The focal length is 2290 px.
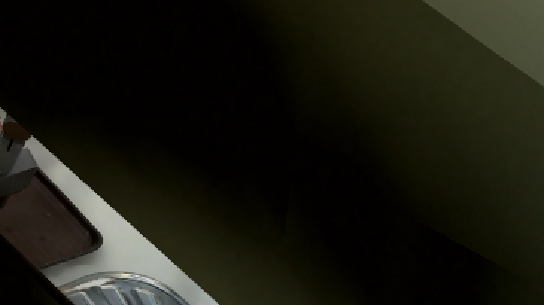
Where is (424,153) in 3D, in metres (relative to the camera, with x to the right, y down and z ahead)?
(0.179, 0.002, 2.697)

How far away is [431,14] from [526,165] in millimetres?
207

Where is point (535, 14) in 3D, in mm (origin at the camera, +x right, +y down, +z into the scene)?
(301, -158, 2612)

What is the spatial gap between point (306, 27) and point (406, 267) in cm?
31.8

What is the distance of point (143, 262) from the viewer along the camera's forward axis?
4.40 metres

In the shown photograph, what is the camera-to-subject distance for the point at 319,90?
2823 mm

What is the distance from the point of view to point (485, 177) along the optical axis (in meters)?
2.62

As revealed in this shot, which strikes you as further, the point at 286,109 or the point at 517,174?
the point at 286,109

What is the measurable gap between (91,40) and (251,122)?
1.181 feet

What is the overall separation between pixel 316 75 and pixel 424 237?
0.806 feet

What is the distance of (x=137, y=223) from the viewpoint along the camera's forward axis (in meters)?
3.27

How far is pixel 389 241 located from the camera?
280.5 centimetres

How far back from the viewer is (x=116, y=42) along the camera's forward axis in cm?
316.5

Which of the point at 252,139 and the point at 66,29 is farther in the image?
the point at 66,29

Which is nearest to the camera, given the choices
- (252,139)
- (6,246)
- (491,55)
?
(491,55)

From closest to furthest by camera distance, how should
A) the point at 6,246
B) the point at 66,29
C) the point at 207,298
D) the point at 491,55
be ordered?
the point at 491,55
the point at 66,29
the point at 6,246
the point at 207,298

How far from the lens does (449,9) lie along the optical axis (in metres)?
2.60

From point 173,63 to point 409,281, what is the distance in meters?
0.49

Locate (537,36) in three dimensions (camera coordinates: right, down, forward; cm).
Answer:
(29.8, -13.1, 257.4)

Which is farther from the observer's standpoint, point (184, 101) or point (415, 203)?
point (184, 101)

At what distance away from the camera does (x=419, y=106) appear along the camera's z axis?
105.33 inches

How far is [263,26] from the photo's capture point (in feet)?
9.44

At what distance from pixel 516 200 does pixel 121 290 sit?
1835 mm
